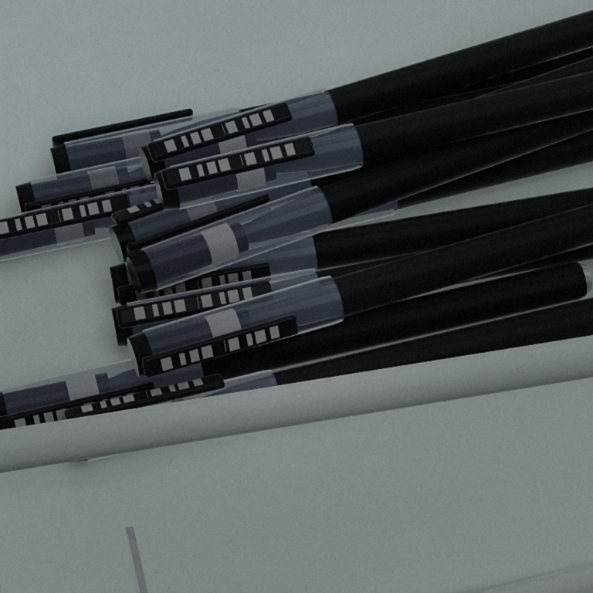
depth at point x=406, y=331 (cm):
51.2
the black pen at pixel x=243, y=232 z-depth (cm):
51.8
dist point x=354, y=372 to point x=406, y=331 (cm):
2.0
